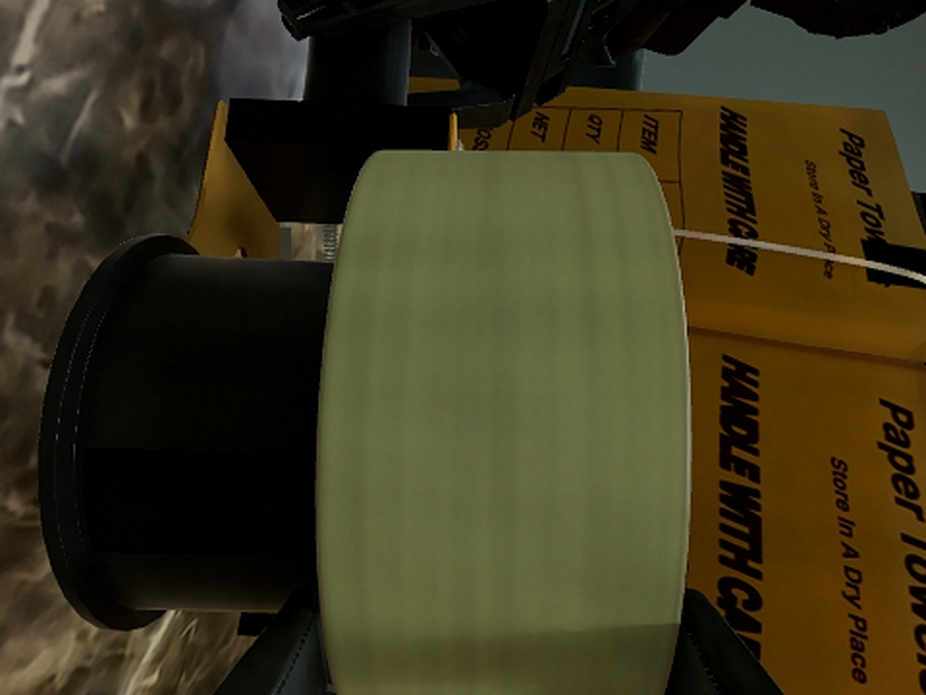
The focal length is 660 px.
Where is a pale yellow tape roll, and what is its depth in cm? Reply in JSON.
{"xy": [566, 528], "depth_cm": 8.4}
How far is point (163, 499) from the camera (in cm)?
10.7
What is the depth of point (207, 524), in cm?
10.9
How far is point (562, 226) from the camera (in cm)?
9.5
